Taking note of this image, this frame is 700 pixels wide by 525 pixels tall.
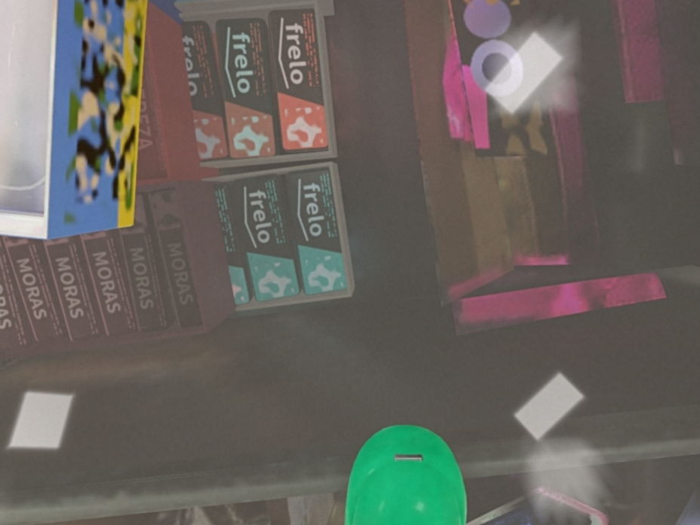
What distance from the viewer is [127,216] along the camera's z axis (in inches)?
4.70

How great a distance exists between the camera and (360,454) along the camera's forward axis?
4.83 inches

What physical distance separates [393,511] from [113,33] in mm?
120

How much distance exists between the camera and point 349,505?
115 millimetres

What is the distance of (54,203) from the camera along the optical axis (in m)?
0.093

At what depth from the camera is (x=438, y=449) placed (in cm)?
11.5

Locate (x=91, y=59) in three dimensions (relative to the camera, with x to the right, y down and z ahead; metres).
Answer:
(-0.051, -0.040, 0.098)

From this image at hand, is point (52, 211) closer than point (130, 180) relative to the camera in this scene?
Yes

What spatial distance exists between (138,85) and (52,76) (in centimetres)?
2.9

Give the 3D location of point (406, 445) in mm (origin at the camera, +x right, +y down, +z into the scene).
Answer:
(14, 45, 115)

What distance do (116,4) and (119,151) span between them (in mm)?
31

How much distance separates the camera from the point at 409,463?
110 mm

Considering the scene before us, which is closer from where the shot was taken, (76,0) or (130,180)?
(76,0)

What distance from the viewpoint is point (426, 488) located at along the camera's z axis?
0.106 m

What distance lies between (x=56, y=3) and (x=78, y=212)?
3.8 centimetres

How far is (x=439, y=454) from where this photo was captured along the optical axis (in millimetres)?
113

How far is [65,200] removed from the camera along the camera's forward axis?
0.316 ft

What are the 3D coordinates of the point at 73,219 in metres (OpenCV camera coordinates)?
(-0.055, -0.009, 0.100)

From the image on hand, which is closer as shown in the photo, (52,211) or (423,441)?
(52,211)

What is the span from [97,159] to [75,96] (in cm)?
1.4
